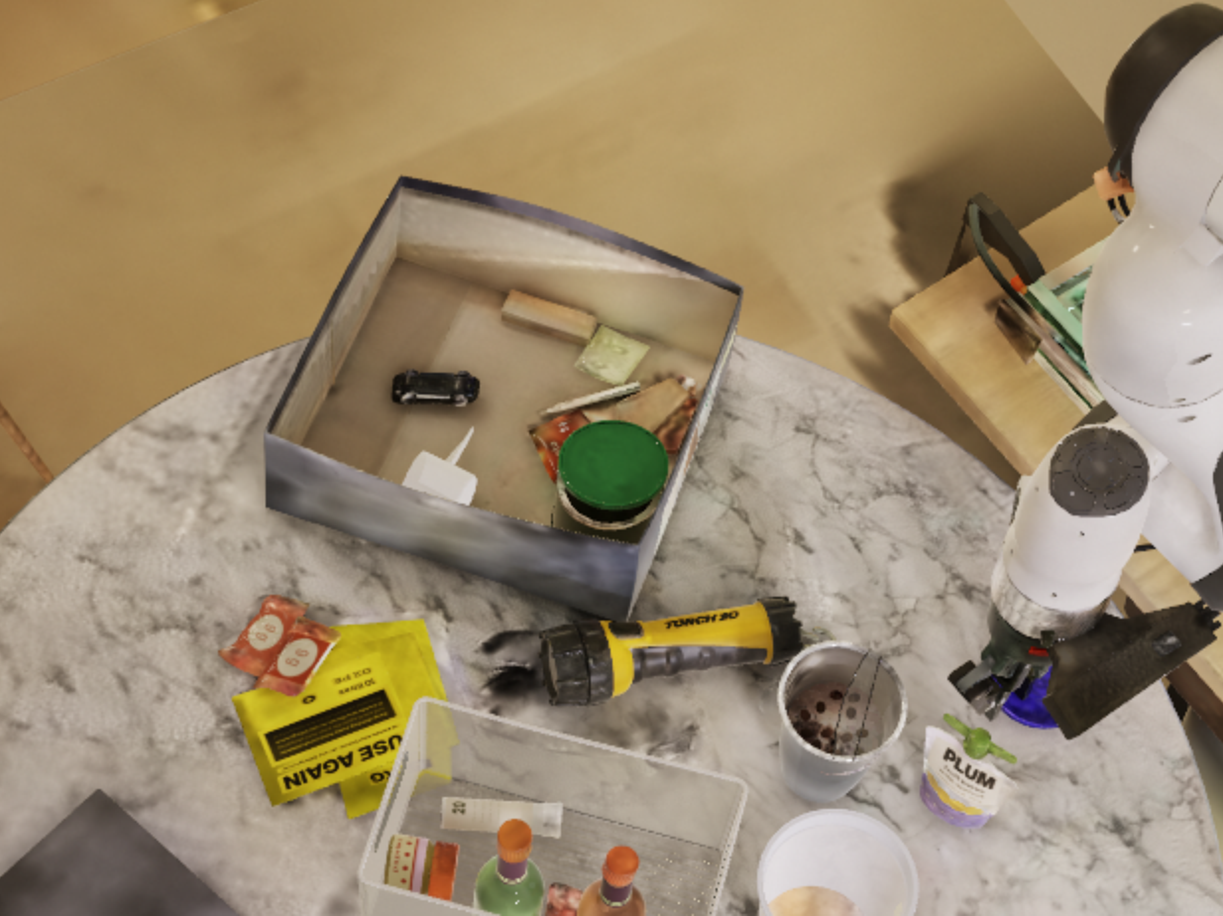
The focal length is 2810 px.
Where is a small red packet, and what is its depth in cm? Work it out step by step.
Pixel: (266, 641)
Edge pixels: (236, 667), (287, 597)
Size in pixels = sqrt((287 - 236)**2 + (667 - 597)**2) = 87 px
True size ~ 7.2 cm
Distance = focal length * true size / size in pixels = 2810 * 7.2 / 87 = 232.6 cm
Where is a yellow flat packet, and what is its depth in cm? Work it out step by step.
Pixel: (341, 708)
Edge pixels: (252, 755), (442, 686)
Size in pixels = sqrt((442 - 252)**2 + (755 - 686)**2) = 202 px
True size ~ 15.6 cm
Distance = focal length * true size / size in pixels = 2810 * 15.6 / 202 = 217.0 cm
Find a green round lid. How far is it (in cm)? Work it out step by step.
Pixel: (617, 470)
Edge pixels: (557, 464), (667, 464)
Size in pixels = 667 - 557 = 110 px
True size ~ 8.8 cm
Distance = focal length * true size / size in pixels = 2810 * 8.8 / 110 = 224.8 cm
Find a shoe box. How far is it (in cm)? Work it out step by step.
Pixel: (441, 258)
Edge pixels: (315, 327), (695, 453)
Size in pixels = sqrt((695 - 315)**2 + (453 - 327)**2) = 400 px
True size ~ 32.4 cm
Distance = focal length * true size / size in pixels = 2810 * 32.4 / 400 = 227.6 cm
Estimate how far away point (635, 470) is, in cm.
224.1
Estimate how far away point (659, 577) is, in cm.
227.8
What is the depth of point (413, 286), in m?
2.395
